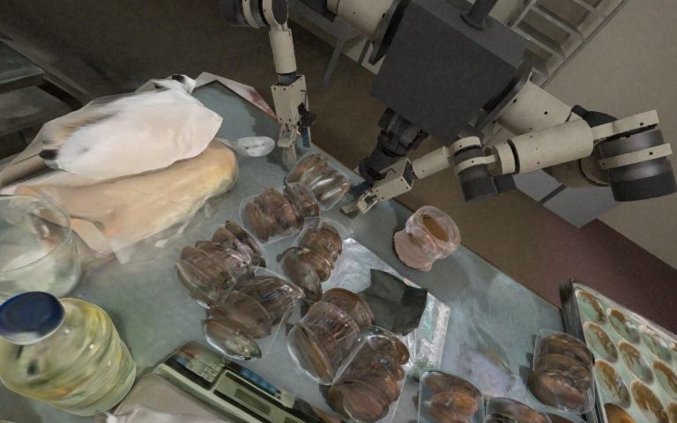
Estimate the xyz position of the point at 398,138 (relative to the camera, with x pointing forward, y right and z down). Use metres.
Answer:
(0.984, 0.201, -0.242)

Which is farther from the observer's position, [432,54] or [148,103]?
[432,54]

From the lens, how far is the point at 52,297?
0.224 metres

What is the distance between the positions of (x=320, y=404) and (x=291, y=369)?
0.236 feet

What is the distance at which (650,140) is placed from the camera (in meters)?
0.467

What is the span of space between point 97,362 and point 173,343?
0.681ft

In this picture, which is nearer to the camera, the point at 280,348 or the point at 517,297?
the point at 280,348

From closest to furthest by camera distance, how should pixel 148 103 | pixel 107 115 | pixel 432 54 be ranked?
pixel 107 115 → pixel 148 103 → pixel 432 54

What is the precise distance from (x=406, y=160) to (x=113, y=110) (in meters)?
0.570

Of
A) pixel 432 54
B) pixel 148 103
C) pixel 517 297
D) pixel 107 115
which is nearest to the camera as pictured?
pixel 107 115

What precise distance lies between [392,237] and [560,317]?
1.784 feet

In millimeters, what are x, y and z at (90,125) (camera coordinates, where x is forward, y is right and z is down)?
(465, -390, -135)

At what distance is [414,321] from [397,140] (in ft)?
2.006

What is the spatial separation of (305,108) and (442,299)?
1.831 ft

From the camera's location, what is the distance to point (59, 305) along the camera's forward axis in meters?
0.225

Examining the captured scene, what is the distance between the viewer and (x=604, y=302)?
0.890 metres

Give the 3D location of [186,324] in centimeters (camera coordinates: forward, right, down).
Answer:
(48.6, -25.0, 18.6)

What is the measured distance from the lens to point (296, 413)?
0.429 meters

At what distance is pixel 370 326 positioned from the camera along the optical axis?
1.664ft

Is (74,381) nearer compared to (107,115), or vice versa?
(74,381)

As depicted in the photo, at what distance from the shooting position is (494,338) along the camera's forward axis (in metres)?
0.707

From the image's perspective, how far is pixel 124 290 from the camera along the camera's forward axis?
0.482 m

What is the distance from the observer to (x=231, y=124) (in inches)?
32.06
